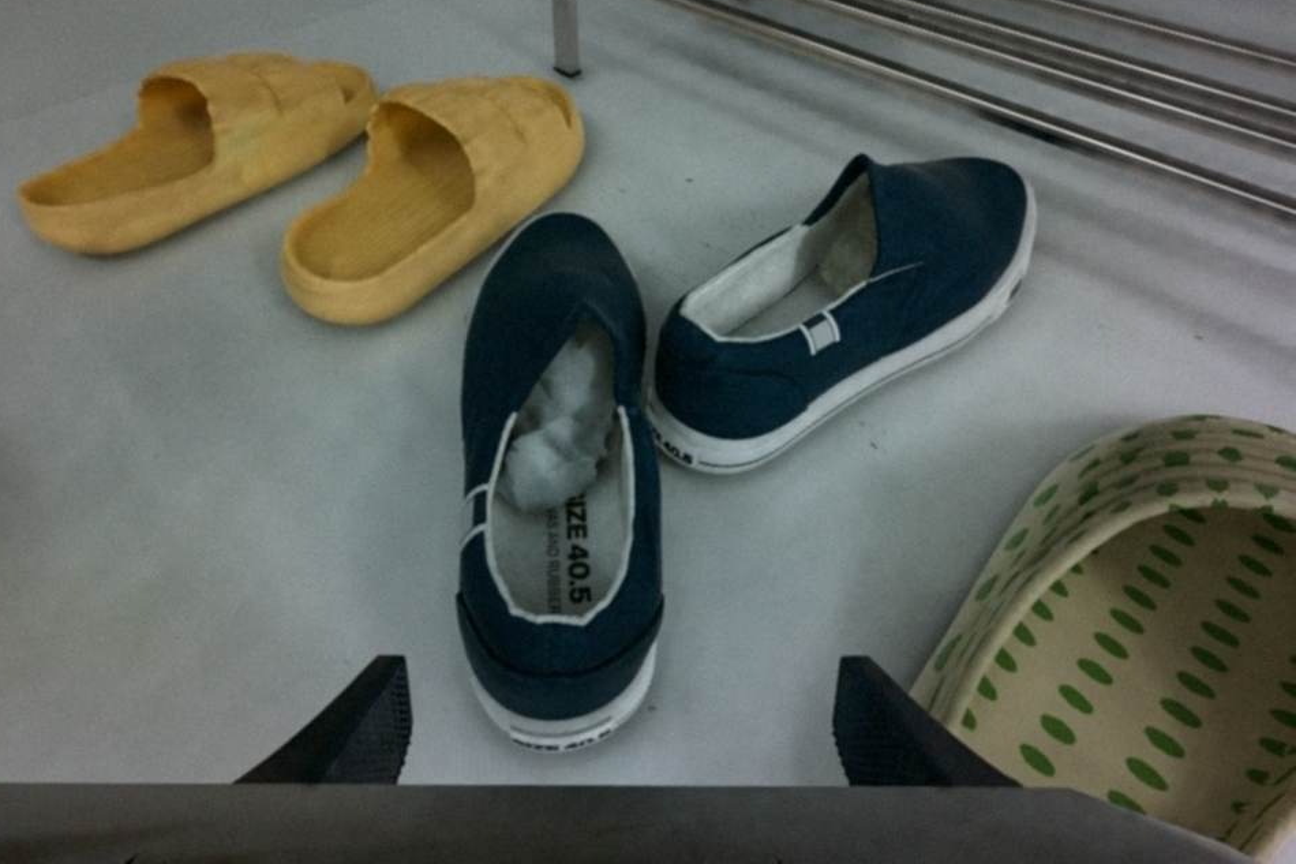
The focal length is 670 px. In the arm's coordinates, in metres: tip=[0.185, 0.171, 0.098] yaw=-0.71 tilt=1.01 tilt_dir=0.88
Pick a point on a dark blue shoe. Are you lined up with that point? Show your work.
Dark blue shoe: at (546, 593)
Where the gripper would land if lowered vertically: (618, 768)
Offset right in the picture ≈ -0.026 m
Offset up in the picture ≈ 0.054 m
Picture right, in the arm's axes = (cos(yaw), sin(yaw)) = (cos(-0.71), sin(-0.71)) = (0.758, -0.652)
Picture up, in the arm's axes = (-sin(yaw), cos(yaw)) = (0.652, 0.758)
Move = offset right × picture right + offset up × picture up = -0.026 × (0.758, -0.652) + 0.054 × (0.652, 0.758) = (0.016, 0.058) m
Goal = tip + move = (0.185, 0.171) + (0.016, 0.058) = (0.201, 0.229) m
Distance to move = √(0.016² + 0.058²) = 0.060 m
Lined up (within 0.02 m)? 0.060 ≥ 0.02, so no
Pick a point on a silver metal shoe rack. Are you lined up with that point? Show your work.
Silver metal shoe rack: at (1176, 115)
Where the gripper would land if lowered vertically: (618, 768)
Offset right in the picture ≈ 0.295 m
Offset up in the picture ≈ 0.292 m
Picture right, in the arm's axes = (cos(yaw), sin(yaw)) = (cos(-0.71), sin(-0.71)) = (0.758, -0.652)
Picture up, in the arm's axes = (-sin(yaw), cos(yaw)) = (0.652, 0.758)
Move = offset right × picture right + offset up × picture up = 0.295 × (0.758, -0.652) + 0.292 × (0.652, 0.758) = (0.414, 0.029) m
Goal = tip + move = (0.185, 0.171) + (0.414, 0.029) = (0.599, 0.200) m
Distance to move = √(0.414² + 0.029²) = 0.415 m
Lined up (within 0.02 m)? 0.415 ≥ 0.02, so no
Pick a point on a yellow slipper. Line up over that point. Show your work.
Yellow slipper: at (388, 239)
Where the gripper would land if lowered vertically: (618, 768)
Offset right in the picture ≈ -0.130 m
Offset up in the picture ≈ 0.275 m
Picture right, in the arm's axes = (cos(yaw), sin(yaw)) = (cos(-0.71), sin(-0.71)) = (0.758, -0.652)
Picture up, in the arm's axes = (-sin(yaw), cos(yaw)) = (0.652, 0.758)
Move = offset right × picture right + offset up × picture up = -0.130 × (0.758, -0.652) + 0.275 × (0.652, 0.758) = (0.081, 0.293) m
Goal = tip + move = (0.185, 0.171) + (0.081, 0.293) = (0.266, 0.464) m
Distance to move = √(0.081² + 0.293²) = 0.304 m
Lined up before the move (within 0.02 m)? 0.304 ≥ 0.02, so no
